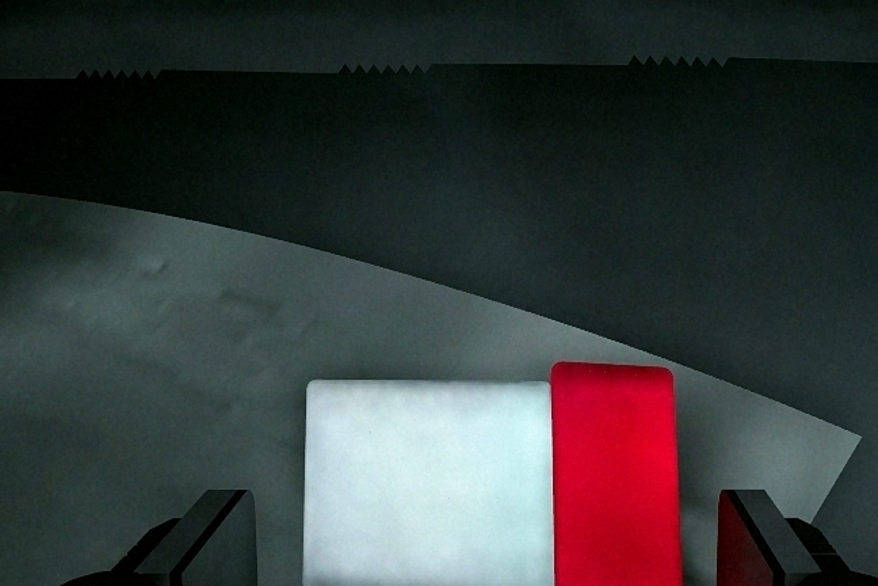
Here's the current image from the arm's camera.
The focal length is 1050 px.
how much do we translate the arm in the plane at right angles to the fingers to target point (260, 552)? 4.2 centimetres to the left, 0.7 centimetres down.
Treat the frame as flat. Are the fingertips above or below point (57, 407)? Below.
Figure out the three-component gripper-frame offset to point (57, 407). 8.1 centimetres to the left, 1.8 centimetres up, 1.9 centimetres forward.
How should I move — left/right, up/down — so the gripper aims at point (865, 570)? 7.0 centimetres to the right, 1.2 centimetres down.
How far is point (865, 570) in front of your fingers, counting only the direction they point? 1.4 centimetres.
